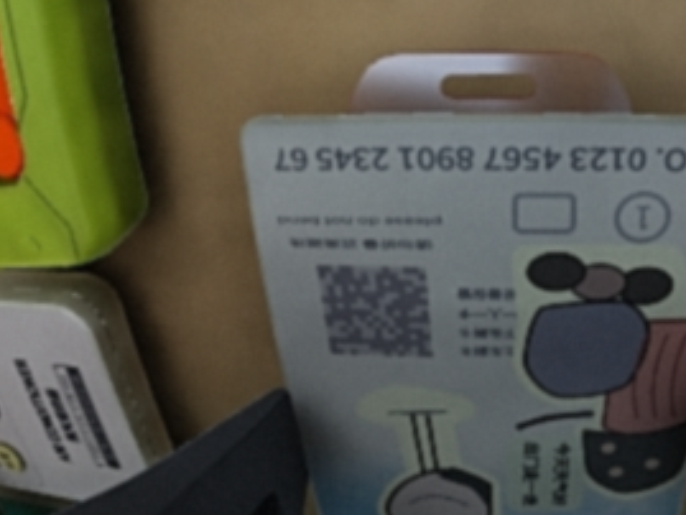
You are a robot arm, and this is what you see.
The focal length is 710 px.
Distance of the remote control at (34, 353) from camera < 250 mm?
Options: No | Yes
Yes
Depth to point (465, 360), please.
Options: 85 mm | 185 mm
85 mm
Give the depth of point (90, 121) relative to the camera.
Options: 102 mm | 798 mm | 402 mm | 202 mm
102 mm
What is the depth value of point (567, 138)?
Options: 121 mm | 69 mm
69 mm
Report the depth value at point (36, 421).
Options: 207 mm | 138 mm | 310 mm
138 mm
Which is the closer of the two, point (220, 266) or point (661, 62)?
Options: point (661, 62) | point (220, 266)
point (661, 62)
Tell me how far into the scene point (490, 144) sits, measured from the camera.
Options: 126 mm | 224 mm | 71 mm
71 mm
